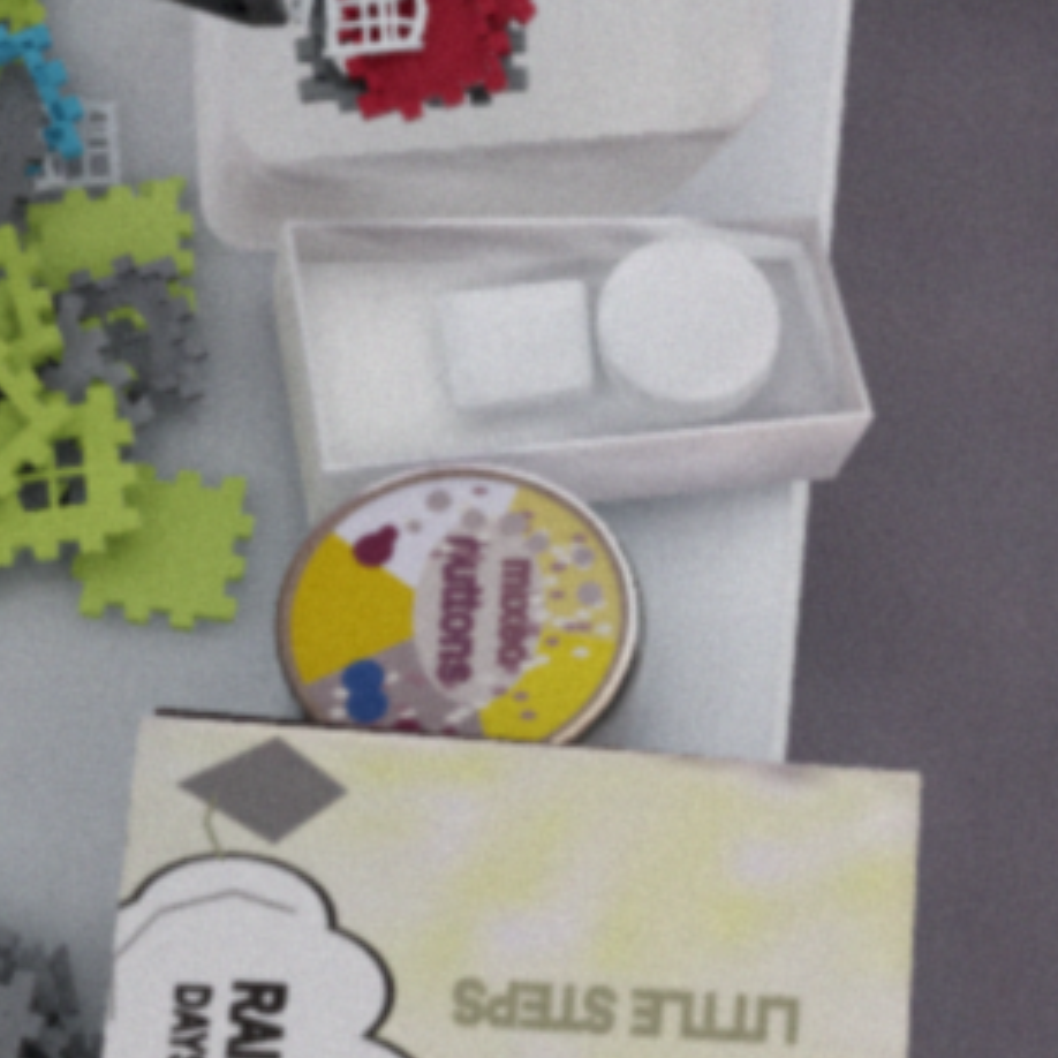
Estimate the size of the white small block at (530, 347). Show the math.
Physical span ≈ 4.6 cm
Opposite edges: (446, 356), (590, 341)
Span in pixels = √((590 − 446)² + (356 − 341)²) = 145 px
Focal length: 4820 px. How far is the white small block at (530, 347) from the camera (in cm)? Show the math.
Depth = focal length × physical span ÷ span in pixels = 4820 × 4.6 ÷ 145 = 152.9 cm
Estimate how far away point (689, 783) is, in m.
1.403
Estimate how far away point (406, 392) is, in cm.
152.2
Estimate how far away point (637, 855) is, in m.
1.393
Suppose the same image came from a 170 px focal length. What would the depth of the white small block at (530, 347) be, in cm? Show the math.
Depth = focal length × physical span ÷ span in pixels = 170 × 4.6 ÷ 145 = 5.4 cm
